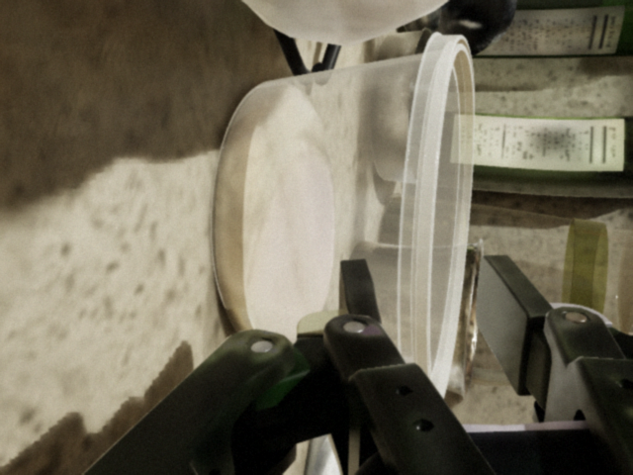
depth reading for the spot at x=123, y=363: 16.8cm.
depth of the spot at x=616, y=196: 49.9cm.
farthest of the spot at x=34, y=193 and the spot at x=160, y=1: The spot at x=160, y=1.
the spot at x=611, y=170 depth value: 46.7cm.
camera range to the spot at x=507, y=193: 54.2cm.
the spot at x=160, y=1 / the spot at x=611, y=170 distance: 40.2cm.
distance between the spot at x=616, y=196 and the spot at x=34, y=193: 48.1cm.
